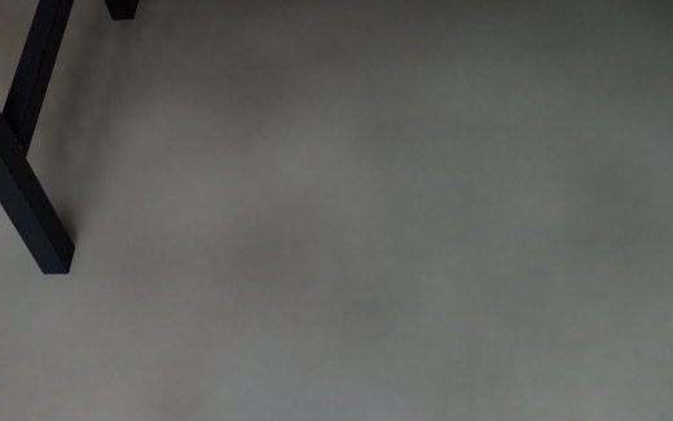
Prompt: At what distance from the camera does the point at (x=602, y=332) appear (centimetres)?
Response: 89.9 cm

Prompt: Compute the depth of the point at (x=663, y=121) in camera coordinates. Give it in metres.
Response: 1.015 m

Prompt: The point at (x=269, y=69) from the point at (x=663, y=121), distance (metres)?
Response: 0.375 m

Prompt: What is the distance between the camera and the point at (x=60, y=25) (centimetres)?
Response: 99.5 cm

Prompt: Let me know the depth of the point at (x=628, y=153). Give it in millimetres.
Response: 999 mm

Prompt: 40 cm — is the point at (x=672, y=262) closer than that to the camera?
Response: No

